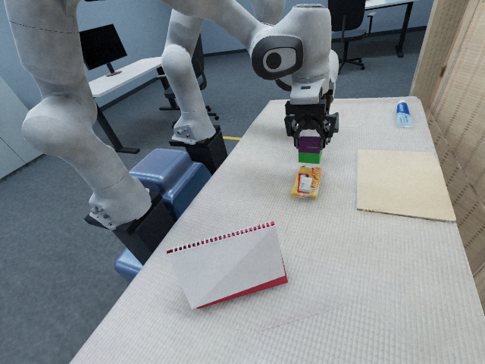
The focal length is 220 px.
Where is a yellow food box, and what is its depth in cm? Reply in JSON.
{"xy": [302, 172], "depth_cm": 75.2}
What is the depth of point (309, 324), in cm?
43.9
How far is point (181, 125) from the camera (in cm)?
103.8
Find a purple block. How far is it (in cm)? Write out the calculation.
Location: (302, 141)
Endpoints: (298, 145), (320, 145)
Size in pixels = 320 - 298 = 22 px
True size ~ 6.2 cm
Depth = focal length * true size / size in pixels = 220 * 6.2 / 22 = 62.0 cm
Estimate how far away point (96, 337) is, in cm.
49.2
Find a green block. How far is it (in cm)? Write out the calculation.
Location: (314, 158)
Endpoints: (298, 156), (321, 156)
Size in pixels = 321 - 298 = 23 px
True size ~ 6.6 cm
Depth = focal length * true size / size in pixels = 220 * 6.6 / 23 = 63.1 cm
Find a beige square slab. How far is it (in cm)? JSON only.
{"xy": [417, 195], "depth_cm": 61.1}
